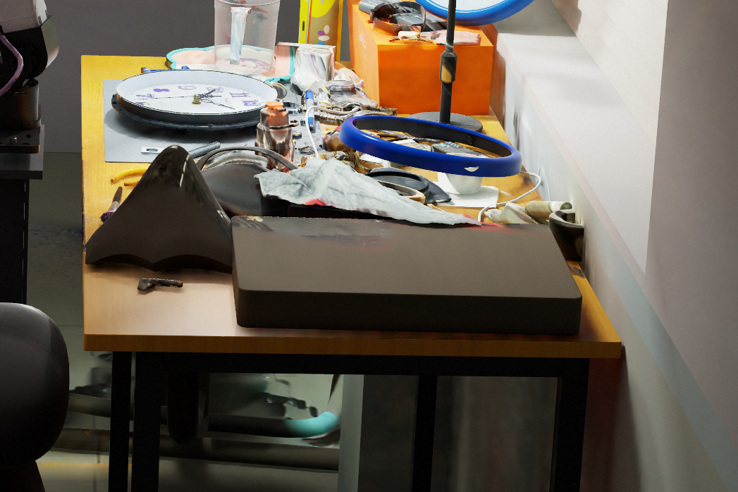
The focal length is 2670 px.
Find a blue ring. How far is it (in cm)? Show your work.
Pixel: (498, 147)
Edges: (340, 127), (521, 164)
Size in pixels = sqrt((521 - 340)^2 + (164 - 127)^2) = 185 px
Real size: about 24.6 cm
Distance = focal length * real size / size in pixels = 2670 * 24.6 / 185 = 355.0 cm
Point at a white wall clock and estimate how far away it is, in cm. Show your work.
Pixel: (215, 95)
Edges: (111, 99), (279, 99)
Size in pixels = 279 - 111 = 168 px
Real size: about 24.0 cm
Distance = focal length * real size / size in pixels = 2670 * 24.0 / 168 = 381.4 cm
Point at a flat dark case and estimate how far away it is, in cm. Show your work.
Pixel: (428, 274)
Edges: (232, 271), (575, 279)
Size in pixels = sqrt((575 - 232)^2 + (279 - 271)^2) = 343 px
Real size: about 39.5 cm
Distance = focal length * real size / size in pixels = 2670 * 39.5 / 343 = 307.5 cm
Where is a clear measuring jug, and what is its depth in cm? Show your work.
Pixel: (247, 25)
Edges: (214, 29), (276, 29)
Size in pixels = 276 - 214 = 62 px
Real size: about 9.2 cm
Distance = focal length * real size / size in pixels = 2670 * 9.2 / 62 = 396.2 cm
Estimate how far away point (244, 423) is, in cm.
476.4
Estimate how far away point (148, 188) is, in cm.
325.8
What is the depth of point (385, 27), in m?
3.883
